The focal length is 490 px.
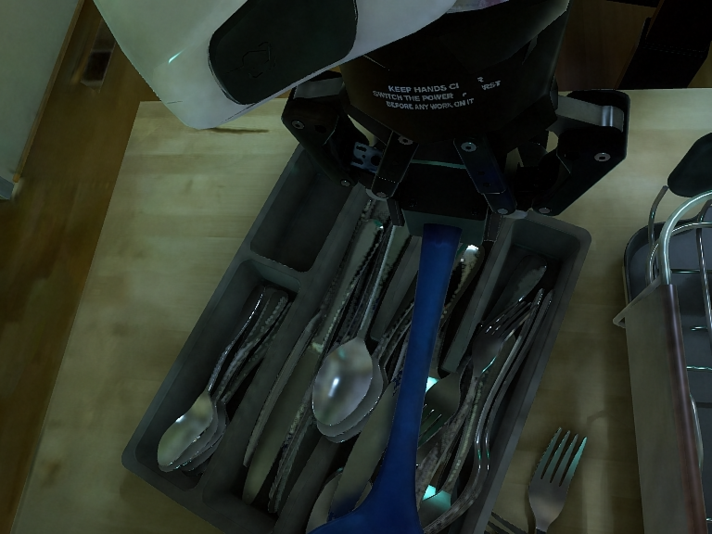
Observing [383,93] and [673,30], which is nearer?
[383,93]

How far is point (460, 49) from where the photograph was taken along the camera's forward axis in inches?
4.90

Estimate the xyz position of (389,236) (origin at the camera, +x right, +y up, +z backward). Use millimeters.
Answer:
(29, 26, -424)

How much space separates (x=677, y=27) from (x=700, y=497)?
74.3 centimetres

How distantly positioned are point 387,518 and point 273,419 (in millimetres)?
167

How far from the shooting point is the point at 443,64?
5.10 inches

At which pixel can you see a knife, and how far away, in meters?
[267, 440], 0.390 meters

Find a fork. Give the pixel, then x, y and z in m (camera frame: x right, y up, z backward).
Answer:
(480,356), at (0.093, -0.067, -0.365)

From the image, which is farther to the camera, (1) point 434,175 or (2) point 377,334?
(2) point 377,334

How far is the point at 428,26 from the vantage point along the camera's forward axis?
122 millimetres

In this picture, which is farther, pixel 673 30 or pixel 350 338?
pixel 673 30

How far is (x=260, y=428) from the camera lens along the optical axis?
39.4cm

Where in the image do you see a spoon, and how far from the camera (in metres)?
(333, 377), 0.385 metres

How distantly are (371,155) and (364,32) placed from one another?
0.149 metres

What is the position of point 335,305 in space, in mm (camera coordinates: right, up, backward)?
(-17, -32, -408)

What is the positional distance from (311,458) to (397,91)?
294mm

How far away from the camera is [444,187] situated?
10.35 inches

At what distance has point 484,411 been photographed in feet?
1.172

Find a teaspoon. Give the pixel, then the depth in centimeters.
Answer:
[169,445], 36.2 centimeters

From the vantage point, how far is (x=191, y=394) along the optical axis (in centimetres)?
41.3

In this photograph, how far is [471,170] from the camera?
20.6 centimetres
